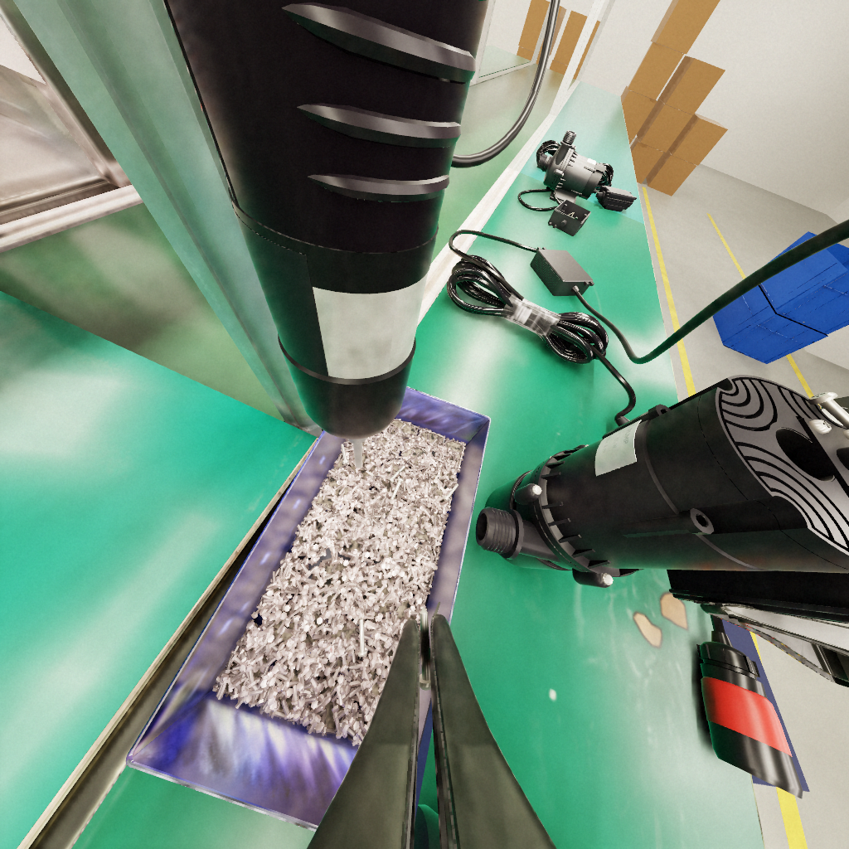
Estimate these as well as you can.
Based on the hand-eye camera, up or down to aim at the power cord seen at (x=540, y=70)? up
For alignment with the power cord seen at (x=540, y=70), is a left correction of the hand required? no
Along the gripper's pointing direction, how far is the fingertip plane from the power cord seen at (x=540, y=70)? around 0.160 m
